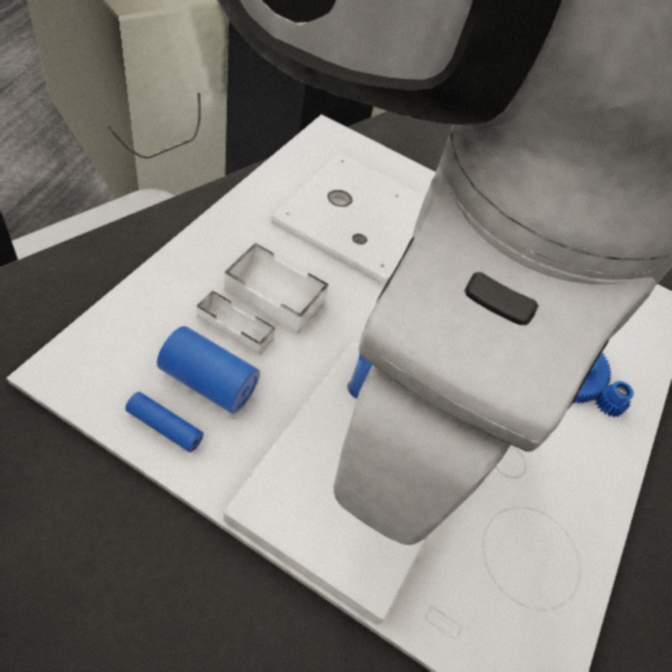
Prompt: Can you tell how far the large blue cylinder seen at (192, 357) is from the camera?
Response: around 0.386 metres

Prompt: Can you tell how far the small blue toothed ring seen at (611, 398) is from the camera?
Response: around 0.444 metres

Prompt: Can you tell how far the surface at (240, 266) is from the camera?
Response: around 0.462 metres

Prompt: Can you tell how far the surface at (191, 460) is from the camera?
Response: around 0.379 metres

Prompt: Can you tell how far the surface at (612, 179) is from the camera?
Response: around 0.165 metres

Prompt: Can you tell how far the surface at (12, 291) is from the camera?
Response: around 0.438 metres

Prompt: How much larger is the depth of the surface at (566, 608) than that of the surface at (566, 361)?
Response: around 0.184 metres

